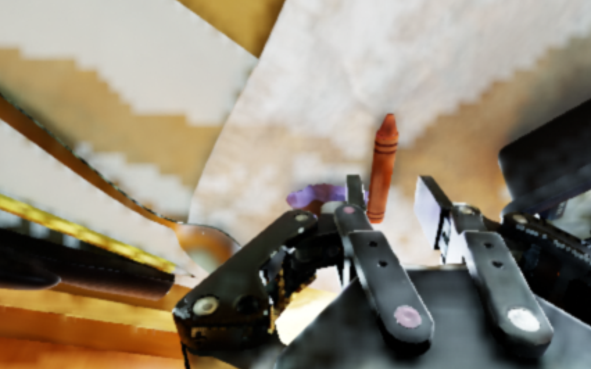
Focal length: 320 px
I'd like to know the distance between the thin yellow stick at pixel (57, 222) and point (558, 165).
11.3 inches.
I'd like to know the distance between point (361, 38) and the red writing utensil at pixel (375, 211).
4.3 inches.
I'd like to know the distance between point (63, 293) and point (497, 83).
14.5 inches.
